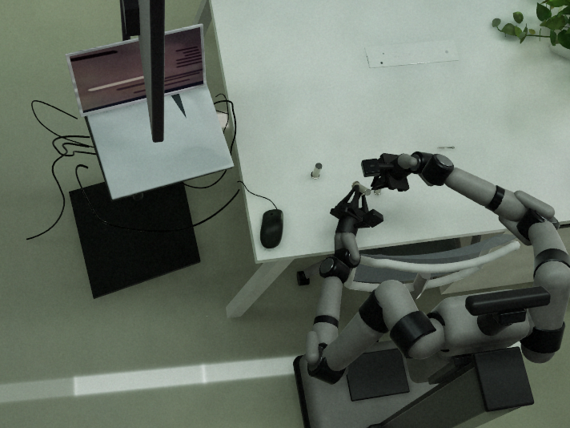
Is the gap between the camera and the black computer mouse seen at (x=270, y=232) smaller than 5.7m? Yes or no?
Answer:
Yes
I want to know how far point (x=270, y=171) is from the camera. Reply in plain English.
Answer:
Estimated at 2.57m.
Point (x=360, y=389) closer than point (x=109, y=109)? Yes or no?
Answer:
No
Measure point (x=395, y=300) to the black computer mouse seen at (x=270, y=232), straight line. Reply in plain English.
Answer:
It comes to 0.56m.
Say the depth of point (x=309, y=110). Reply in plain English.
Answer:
Roughly 2.66m from the viewpoint.
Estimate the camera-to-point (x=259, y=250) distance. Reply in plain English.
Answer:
Maybe 2.48m.
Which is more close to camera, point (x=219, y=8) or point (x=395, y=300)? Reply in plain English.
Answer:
Point (x=395, y=300) sits closer.
